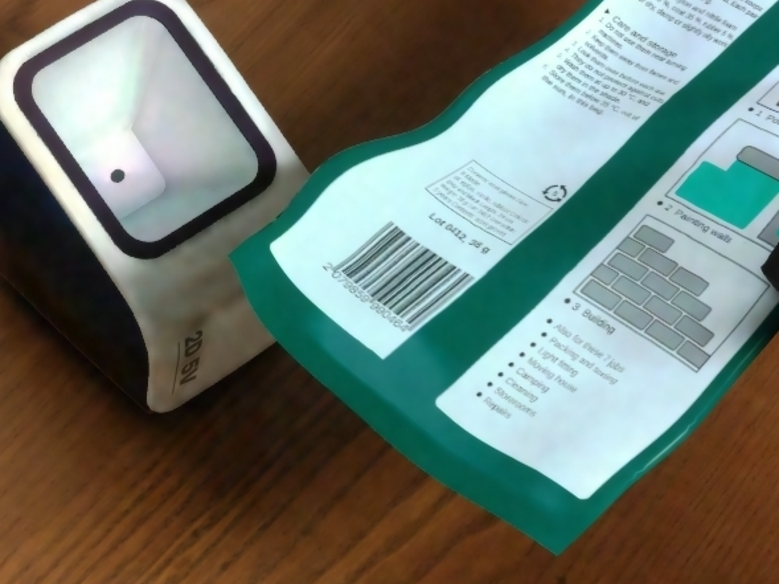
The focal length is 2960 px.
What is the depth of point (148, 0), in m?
1.049
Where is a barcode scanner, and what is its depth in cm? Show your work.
Location: (74, 114)
Edges: (27, 41), (249, 360)
Span in pixels = √((249 − 27)² + (360 − 41)²) = 389 px
Physical span ≈ 14.0 cm
Distance = focal length × physical span / span in pixels = 2960 × 14.0 / 389 = 106.5 cm
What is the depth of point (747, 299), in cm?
91.2
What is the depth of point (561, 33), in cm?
99.8
